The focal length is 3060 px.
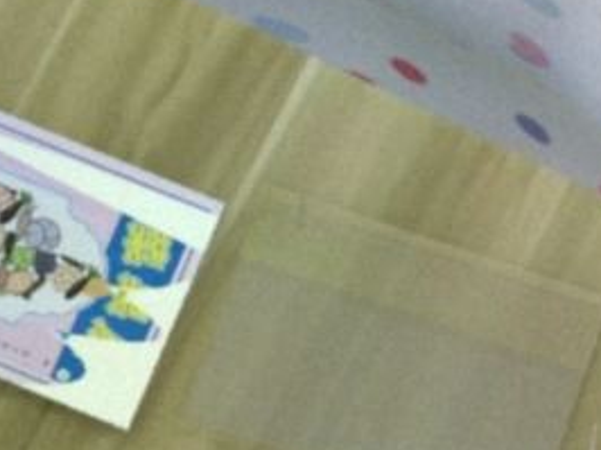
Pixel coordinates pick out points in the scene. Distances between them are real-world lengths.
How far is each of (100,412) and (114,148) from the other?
0.185 meters

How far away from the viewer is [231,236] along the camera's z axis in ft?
5.903

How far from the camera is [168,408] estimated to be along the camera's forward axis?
1.770 meters

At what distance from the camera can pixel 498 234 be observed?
5.888 feet

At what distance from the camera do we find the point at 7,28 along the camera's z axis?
1842 millimetres

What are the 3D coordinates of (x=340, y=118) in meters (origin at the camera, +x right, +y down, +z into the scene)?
(0.023, -0.063, 1.818)

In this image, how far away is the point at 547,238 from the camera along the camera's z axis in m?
1.793

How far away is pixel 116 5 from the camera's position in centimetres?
184.4

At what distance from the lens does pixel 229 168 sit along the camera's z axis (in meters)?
1.812

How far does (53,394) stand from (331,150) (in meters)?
0.232

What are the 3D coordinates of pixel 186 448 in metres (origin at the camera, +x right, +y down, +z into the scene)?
(-0.066, 0.129, 1.763)

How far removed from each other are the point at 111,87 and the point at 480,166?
225 mm

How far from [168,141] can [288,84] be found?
0.079 m

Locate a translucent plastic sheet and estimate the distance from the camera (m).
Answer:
[373, 335], 1.762 m

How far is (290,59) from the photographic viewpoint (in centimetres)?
183.0
